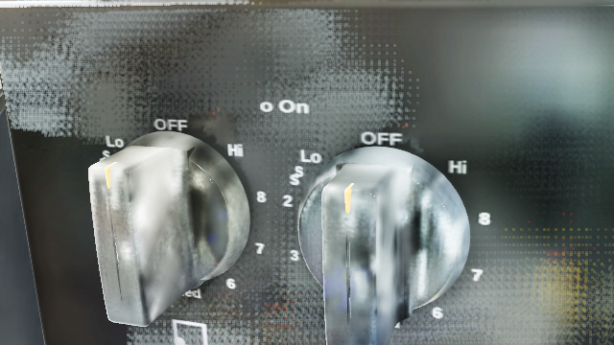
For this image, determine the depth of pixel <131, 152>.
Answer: 22.2 cm
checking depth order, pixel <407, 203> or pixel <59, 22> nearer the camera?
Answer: pixel <407, 203>
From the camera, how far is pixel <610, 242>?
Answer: 20.4 cm
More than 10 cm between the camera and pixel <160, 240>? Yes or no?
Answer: yes
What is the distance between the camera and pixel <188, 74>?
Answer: 23.3 cm
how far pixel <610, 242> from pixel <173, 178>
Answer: 13.3 cm
